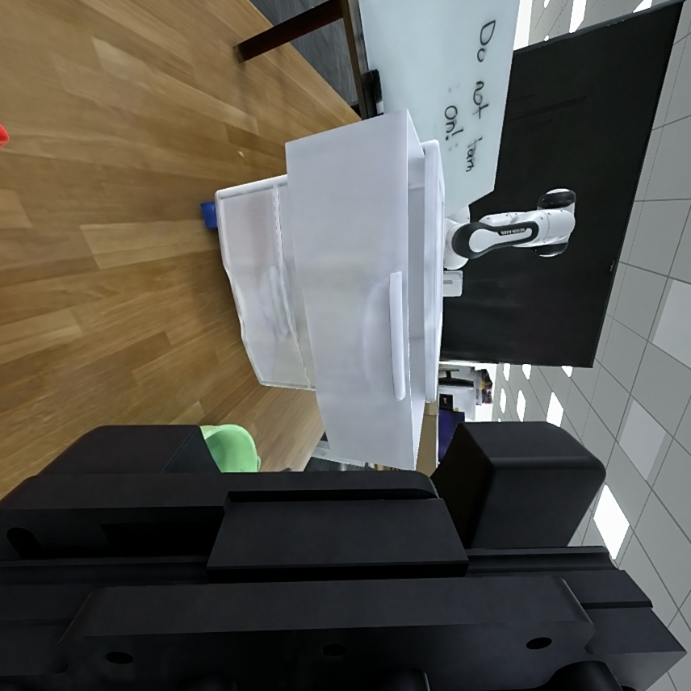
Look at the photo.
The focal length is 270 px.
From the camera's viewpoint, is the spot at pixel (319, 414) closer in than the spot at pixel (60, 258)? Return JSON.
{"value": false}

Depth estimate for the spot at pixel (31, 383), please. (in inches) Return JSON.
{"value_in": 8.5}

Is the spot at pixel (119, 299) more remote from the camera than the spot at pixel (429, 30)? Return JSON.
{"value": false}

